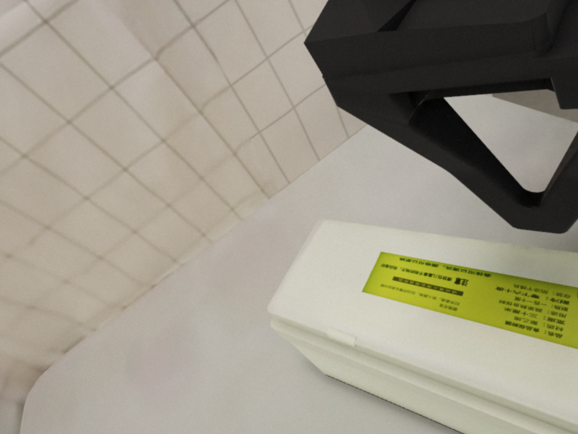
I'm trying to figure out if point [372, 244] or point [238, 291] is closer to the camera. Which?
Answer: point [372, 244]
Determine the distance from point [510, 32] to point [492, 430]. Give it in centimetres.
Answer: 21.3 cm
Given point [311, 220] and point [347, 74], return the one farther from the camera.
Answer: point [311, 220]
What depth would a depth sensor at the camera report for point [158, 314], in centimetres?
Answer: 45.2 cm
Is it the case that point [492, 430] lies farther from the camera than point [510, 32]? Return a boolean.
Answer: true
